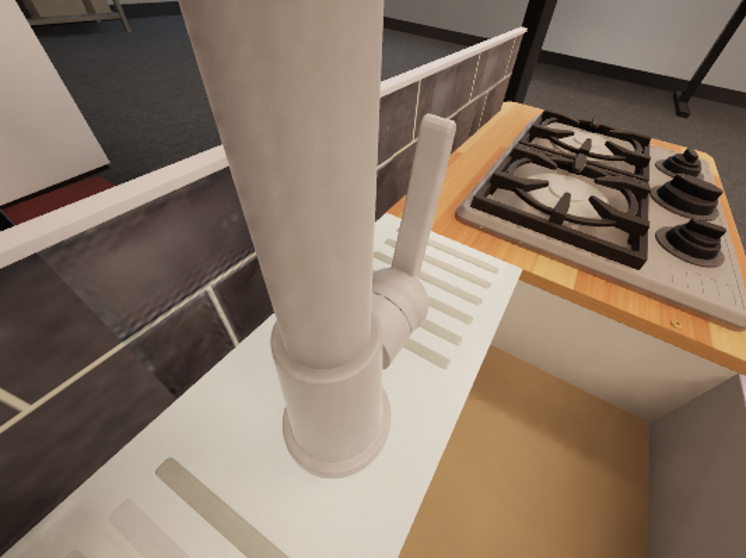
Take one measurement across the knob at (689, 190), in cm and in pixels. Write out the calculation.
Real size ≈ 3.3 cm
Edge pixels: (682, 211), (695, 177)
Apparent size = sqrt((695 - 682)^2 + (211 - 177)^2) = 36 px
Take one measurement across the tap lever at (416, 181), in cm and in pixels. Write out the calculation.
Real size ≈ 7.3 cm
Edge pixels: (398, 307), (427, 113)
Apparent size = sqrt((427 - 398)^2 + (307 - 113)^2) = 196 px
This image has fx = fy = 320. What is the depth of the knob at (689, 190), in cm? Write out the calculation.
Distance from the camera = focal length * real size / apparent size = 320 * 3.3 / 36 = 29.3 cm
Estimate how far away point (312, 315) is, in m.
0.074
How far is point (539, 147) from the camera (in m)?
0.344
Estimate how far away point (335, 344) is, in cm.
8.4
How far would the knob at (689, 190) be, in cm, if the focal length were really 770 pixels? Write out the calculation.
Distance from the camera = focal length * real size / apparent size = 770 * 3.3 / 36 = 70.6 cm
